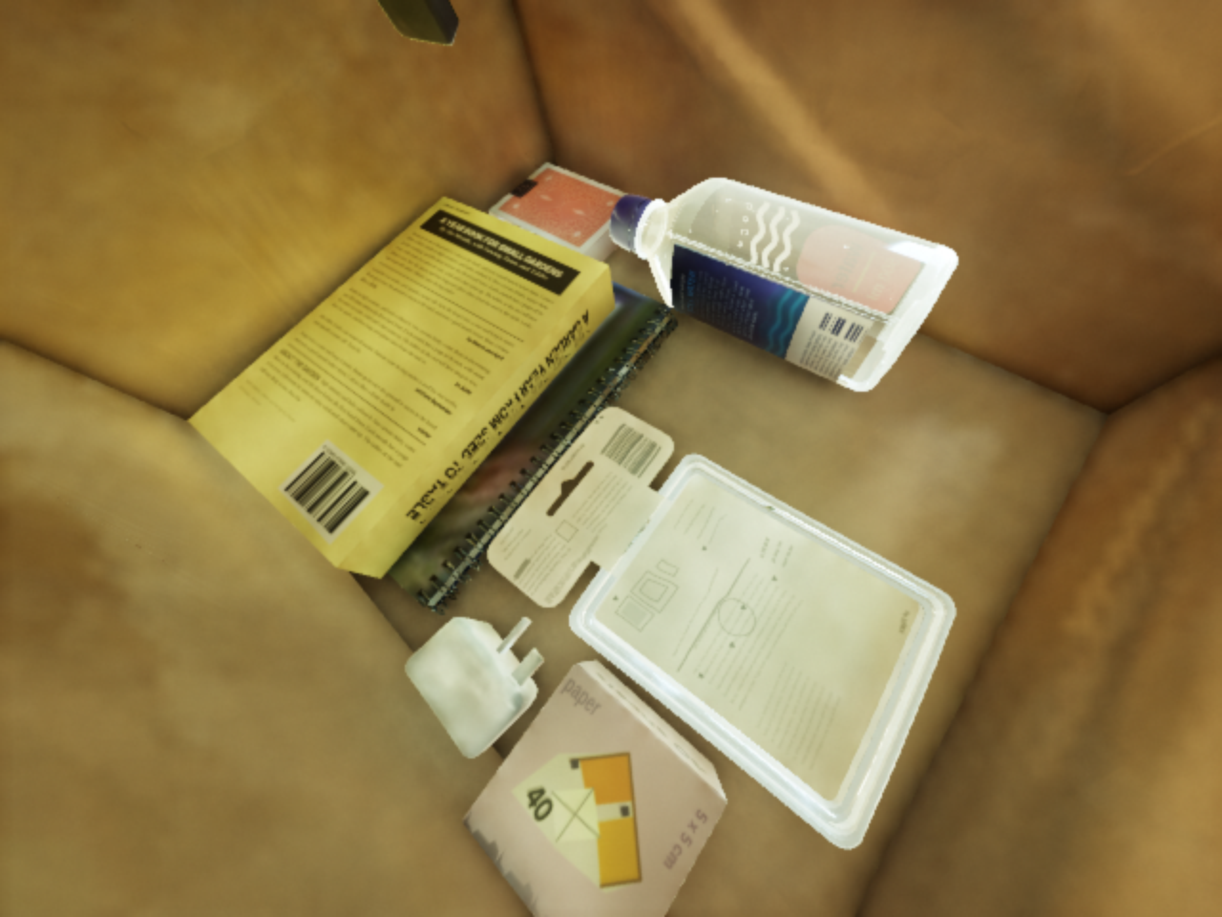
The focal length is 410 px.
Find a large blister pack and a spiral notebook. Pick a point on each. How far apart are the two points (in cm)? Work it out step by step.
Large blister pack: at (762, 583), depth ≈ 17.3 cm
Spiral notebook: at (547, 436), depth ≈ 22.8 cm
Difference in the image plane ≈ 11.7 cm
Depth difference = 22.8 - 17.3 = 5.5 cm
Straight-line distance = sqrt(difference in the image plane^2 + depth difference^2) = sqrt(11.7^2 + 5.5^2) = 12.9 cm
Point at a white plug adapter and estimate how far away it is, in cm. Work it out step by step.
Position in the image: (468, 675)
Edge pixels: (443, 628), (521, 715)
Size in pixels = sqrt((521 - 443)^2 + (715 - 628)^2) = 117 px
Real size ≈ 4.4 cm
Depth = focal length * real size / size in pixels = 410 * 4.4 / 117 = 15.4 cm
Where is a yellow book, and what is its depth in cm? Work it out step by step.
Position in the image: (396, 356)
Edge pixels: (276, 508), (543, 237)
Size in pixels = sqrt((543 - 276)^2 + (508 - 237)^2) = 380 px
Real size ≈ 20.1 cm
Depth = focal length * real size / size in pixels = 410 * 20.1 / 380 = 21.7 cm
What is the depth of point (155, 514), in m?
0.15
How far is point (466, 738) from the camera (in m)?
0.14
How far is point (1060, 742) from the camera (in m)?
0.12
